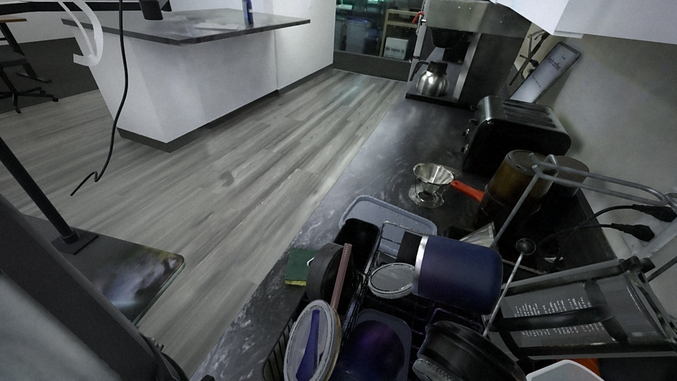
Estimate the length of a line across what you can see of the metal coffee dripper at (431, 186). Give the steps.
Real size: about 12.9 cm
Edge pixels: (426, 207), (437, 164)
Size in the image = sqrt((437 - 426)^2 + (207 - 164)^2) = 44 px
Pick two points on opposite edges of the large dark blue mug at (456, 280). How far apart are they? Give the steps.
Real size: about 8.5 cm
Edge pixels: (451, 305), (465, 241)
Size in the image = sqrt((465 - 451)^2 + (305 - 241)^2) = 66 px
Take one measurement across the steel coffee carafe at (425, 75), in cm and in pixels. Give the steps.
Real size: about 20.1 cm
Edge pixels: (412, 73), (450, 81)
Size in the image = sqrt((450 - 412)^2 + (81 - 73)^2) = 39 px
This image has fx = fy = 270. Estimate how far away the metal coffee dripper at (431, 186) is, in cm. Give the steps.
Depth = focal length * real size / size in the image = 270 * 12.9 / 44 = 79.2 cm
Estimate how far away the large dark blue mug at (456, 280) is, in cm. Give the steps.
Depth = focal length * real size / size in the image = 270 * 8.5 / 66 = 34.8 cm
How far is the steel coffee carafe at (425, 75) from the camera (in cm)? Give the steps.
Depth = focal length * real size / size in the image = 270 * 20.1 / 39 = 139.2 cm
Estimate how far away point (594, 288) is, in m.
0.291
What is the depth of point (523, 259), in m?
0.615
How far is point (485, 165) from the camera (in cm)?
85.9
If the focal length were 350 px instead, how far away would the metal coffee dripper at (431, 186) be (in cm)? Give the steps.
Depth = focal length * real size / size in the image = 350 * 12.9 / 44 = 102.6 cm
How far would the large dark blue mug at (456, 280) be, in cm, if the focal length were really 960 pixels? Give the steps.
Depth = focal length * real size / size in the image = 960 * 8.5 / 66 = 123.6 cm
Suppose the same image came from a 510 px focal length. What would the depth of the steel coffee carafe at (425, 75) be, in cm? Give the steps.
Depth = focal length * real size / size in the image = 510 * 20.1 / 39 = 262.8 cm
